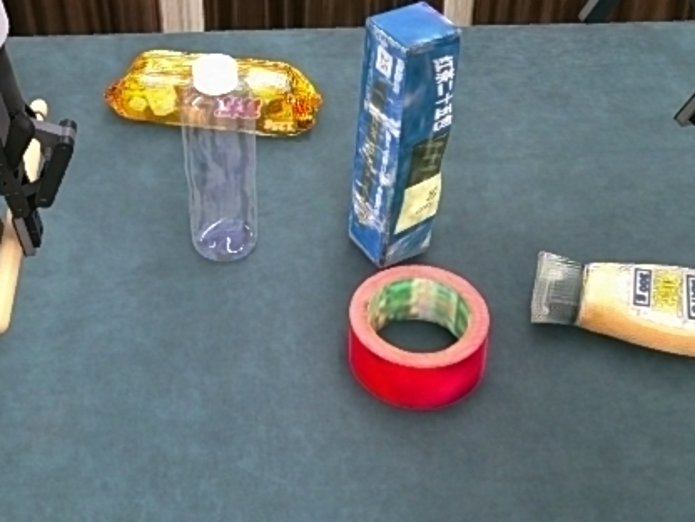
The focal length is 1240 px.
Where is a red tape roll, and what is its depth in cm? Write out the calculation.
Pixel: (435, 301)
Edge pixels: (419, 266), (419, 407)
Size in pixels = 407 - 266 = 141 px
True size ≈ 10.9 cm
Distance from the camera = focal length × true size / size in pixels = 1240 × 10.9 / 141 = 95.9 cm
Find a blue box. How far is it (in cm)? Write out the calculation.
Pixel: (398, 199)
Edge pixels: (392, 264), (415, 3)
Size in pixels = √((415 - 392)² + (264 - 3)²) = 262 px
True size ≈ 21.5 cm
Distance from the camera = focal length × true size / size in pixels = 1240 × 21.5 / 262 = 101.8 cm
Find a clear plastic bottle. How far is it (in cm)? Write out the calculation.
Pixel: (233, 204)
Edge pixels: (185, 171), (255, 166)
Size in pixels = √((255 - 185)² + (171 - 166)²) = 70 px
True size ≈ 5.4 cm
Distance from the camera = focal length × true size / size in pixels = 1240 × 5.4 / 70 = 95.7 cm
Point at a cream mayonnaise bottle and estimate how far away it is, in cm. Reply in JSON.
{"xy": [622, 290], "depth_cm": 92.3}
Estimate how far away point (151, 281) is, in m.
1.004
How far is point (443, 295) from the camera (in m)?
0.939
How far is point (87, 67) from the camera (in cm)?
124.0
